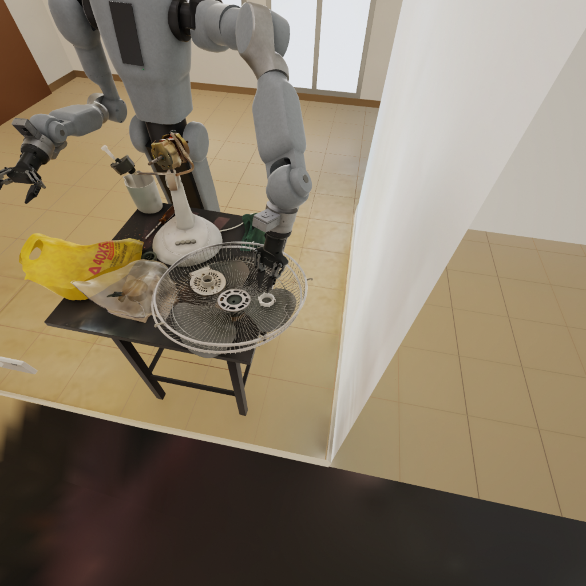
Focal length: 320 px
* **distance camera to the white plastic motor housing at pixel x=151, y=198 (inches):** 45.7
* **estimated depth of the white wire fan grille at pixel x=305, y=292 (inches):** 34.0
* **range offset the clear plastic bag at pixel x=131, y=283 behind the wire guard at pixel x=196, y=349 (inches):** 6.4
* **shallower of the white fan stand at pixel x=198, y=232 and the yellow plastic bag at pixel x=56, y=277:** yellow plastic bag
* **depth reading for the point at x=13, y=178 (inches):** 37.3
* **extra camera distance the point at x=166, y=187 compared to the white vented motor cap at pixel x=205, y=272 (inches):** 17.5
